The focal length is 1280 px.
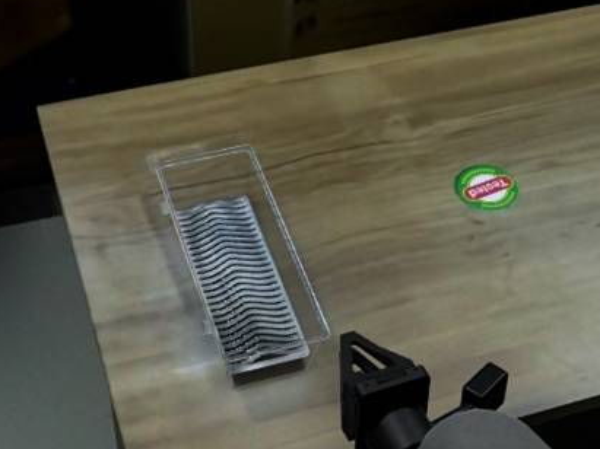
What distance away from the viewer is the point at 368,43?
95.68 inches

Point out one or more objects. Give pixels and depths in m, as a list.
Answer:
- clear plastic container (256, 296): 1.297 m

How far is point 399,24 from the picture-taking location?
7.936 feet

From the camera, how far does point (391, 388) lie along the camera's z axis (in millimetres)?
1064

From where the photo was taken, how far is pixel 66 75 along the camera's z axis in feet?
7.320

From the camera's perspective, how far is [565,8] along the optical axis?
8.255 feet
